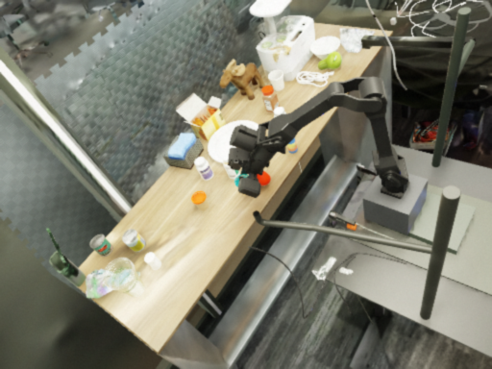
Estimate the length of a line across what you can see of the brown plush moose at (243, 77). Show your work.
Real span ≈ 11.9 cm
Endpoints: (239, 89), (250, 62)
Apparent span = √((250 - 239)² + (89 - 62)²) = 29 px
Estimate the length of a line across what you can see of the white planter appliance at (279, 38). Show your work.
Real span ≈ 23.4 cm
Endpoints: (260, 42), (314, 33)
Apparent span = √((314 - 260)² + (42 - 33)²) = 55 px
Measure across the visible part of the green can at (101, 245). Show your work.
Real span ≈ 7.6 cm
Endpoints: (93, 237), (109, 253)
Apparent span = √((109 - 93)² + (253 - 237)²) = 23 px
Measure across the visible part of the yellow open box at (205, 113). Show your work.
Real span ≈ 17.0 cm
Endpoints: (190, 96), (218, 129)
Apparent span = √((218 - 190)² + (129 - 96)²) = 43 px
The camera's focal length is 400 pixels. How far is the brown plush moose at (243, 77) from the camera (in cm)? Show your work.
Depth = focal length · real span / apparent span = 400 · 11.9 / 29 = 164.1 cm
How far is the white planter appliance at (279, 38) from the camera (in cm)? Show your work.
Depth = focal length · real span / apparent span = 400 · 23.4 / 55 = 170.2 cm
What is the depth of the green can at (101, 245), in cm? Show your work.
Depth = focal length · real span / apparent span = 400 · 7.6 / 23 = 132.2 cm
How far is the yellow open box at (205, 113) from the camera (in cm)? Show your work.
Depth = focal length · real span / apparent span = 400 · 17.0 / 43 = 158.1 cm
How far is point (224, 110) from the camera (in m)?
1.64
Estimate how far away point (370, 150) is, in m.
2.20
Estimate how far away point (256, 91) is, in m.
1.66
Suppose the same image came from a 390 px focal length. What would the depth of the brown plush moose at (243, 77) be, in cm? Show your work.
Depth = focal length · real span / apparent span = 390 · 11.9 / 29 = 160.0 cm
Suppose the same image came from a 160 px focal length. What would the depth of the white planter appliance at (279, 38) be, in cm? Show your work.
Depth = focal length · real span / apparent span = 160 · 23.4 / 55 = 68.1 cm
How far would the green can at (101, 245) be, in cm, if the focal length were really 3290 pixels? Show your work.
Depth = focal length · real span / apparent span = 3290 · 7.6 / 23 = 1087.1 cm
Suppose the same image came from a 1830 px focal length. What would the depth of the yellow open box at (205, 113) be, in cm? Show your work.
Depth = focal length · real span / apparent span = 1830 · 17.0 / 43 = 723.5 cm
